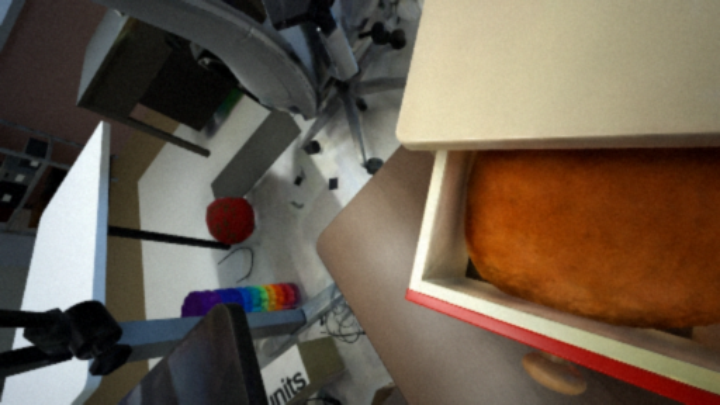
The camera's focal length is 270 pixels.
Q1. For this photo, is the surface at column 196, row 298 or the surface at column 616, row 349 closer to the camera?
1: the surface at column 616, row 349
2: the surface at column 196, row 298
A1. 1: the surface at column 616, row 349

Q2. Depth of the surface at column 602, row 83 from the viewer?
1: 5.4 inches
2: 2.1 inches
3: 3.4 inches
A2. 3: 3.4 inches

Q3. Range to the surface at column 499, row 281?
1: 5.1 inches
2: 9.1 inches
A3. 1: 5.1 inches

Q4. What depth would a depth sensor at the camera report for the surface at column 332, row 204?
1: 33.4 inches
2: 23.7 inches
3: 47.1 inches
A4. 3: 47.1 inches

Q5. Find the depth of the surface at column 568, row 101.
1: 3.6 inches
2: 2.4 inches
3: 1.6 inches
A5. 1: 3.6 inches

